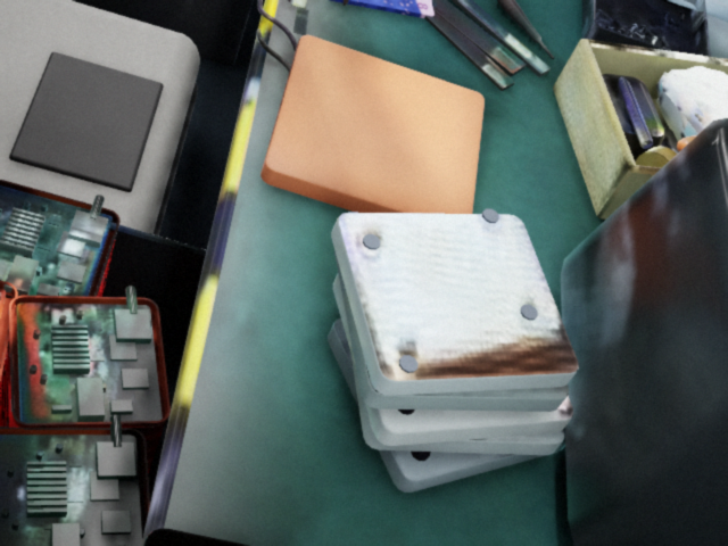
From the camera's point of view, is the circuit board at (113, 375) or the white cover at (416, 309) farther away? Answer: The circuit board is the farther one.
What's the distance from my viewpoint to point (257, 44)? Use cm. Answer: About 86.8 cm.
Is the gap between the camera and point (606, 99) smaller than 200 cm? True or false? Answer: True
Give me the depth of point (555, 38). Use cm. Answer: Depth: 98.1 cm.
